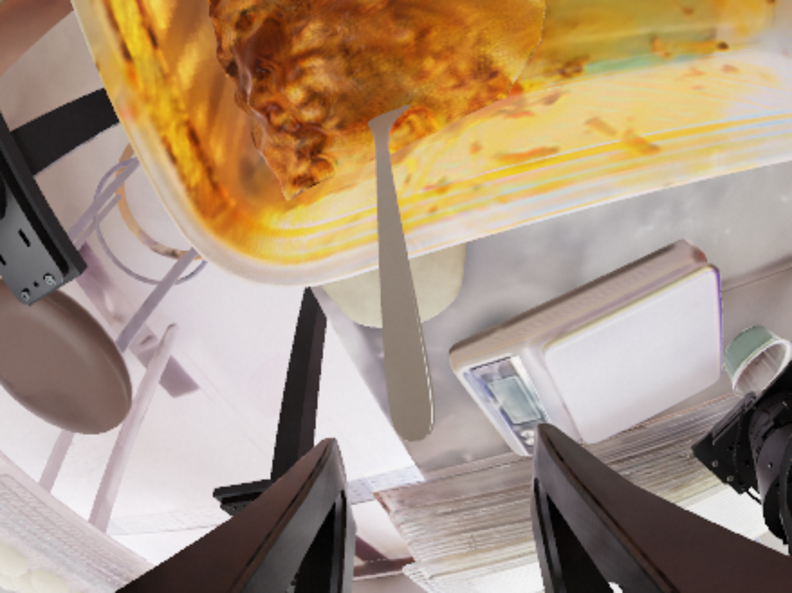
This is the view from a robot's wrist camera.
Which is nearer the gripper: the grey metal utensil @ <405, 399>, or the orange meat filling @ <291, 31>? grey metal utensil
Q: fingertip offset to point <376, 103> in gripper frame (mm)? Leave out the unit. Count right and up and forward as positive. -17, +75, +96
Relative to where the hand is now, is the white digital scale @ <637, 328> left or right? right
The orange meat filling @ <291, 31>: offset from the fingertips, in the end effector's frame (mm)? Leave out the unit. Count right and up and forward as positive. -47, +104, +89
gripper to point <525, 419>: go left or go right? right
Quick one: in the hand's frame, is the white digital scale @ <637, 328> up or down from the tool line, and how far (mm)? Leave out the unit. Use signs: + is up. -75
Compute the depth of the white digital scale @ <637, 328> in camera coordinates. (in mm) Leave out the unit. 312
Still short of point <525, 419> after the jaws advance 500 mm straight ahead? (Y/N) N.
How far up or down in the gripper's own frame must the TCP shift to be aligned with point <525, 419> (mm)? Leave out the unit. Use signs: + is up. -174
